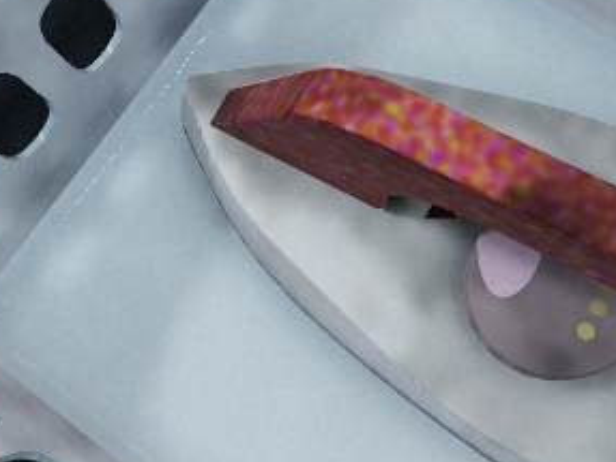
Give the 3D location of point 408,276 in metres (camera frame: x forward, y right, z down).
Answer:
(0.170, 0.020, 0.009)

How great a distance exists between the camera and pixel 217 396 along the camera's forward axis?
7.65 inches

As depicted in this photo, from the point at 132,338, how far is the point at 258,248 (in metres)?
0.039

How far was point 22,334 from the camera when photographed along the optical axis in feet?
0.664

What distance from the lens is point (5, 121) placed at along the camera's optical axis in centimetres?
21.9

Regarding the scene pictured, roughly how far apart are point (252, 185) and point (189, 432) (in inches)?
2.34

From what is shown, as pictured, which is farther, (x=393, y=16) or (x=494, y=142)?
(x=393, y=16)

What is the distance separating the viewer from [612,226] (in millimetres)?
118

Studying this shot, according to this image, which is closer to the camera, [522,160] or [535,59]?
[522,160]

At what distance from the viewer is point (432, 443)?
0.187 meters

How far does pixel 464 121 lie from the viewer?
124 millimetres

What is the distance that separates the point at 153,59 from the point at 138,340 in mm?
69

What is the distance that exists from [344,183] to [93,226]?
73 millimetres

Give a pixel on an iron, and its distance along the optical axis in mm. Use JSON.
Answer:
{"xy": [331, 170], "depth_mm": 160}

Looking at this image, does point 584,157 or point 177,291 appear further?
point 177,291

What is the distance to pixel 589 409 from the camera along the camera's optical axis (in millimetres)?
161

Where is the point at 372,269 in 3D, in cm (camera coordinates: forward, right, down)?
(17.1, 1.3, 0.8)

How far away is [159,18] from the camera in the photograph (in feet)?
0.657
